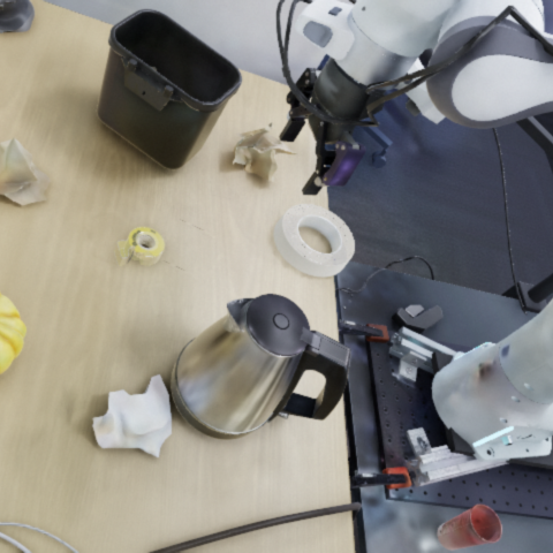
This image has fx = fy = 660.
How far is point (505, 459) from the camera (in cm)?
102.9
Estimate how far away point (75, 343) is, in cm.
83.1
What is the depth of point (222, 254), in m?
1.003
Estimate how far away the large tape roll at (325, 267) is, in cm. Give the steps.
True span: about 13.1 cm
Opposite edges: (285, 212), (343, 269)
Span in pixels = sqrt((343 - 285)^2 + (269 - 212)^2) = 81 px
Distance from the camera = focal length * true span / span in pixels = 660 * 13.1 / 81 = 106.7 cm
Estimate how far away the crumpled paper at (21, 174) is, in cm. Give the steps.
True span: about 7.8 cm
Opposite edges: (18, 202), (24, 148)
Span in pixels = sqrt((24 - 18)^2 + (202 - 148)^2) = 54 px
Distance from the camera = focal length * true span / span in pixels = 660 * 7.8 / 54 = 95.3 cm
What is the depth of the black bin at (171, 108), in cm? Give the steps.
True span: about 18.7 cm
Opposite edges: (109, 50), (213, 126)
Span in pixels = sqrt((213 - 109)^2 + (126 - 50)^2) = 129 px
Distance from the camera = focal length * true span / span in pixels = 660 * 18.7 / 129 = 95.7 cm
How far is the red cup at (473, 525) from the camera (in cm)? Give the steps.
True span: about 9.2 cm
Opposite edges: (437, 532), (499, 521)
Span in pixels = sqrt((499 - 437)^2 + (532 - 521)^2) = 63 px
Distance from the camera = focal length * true span / span in pixels = 660 * 9.2 / 63 = 96.4 cm
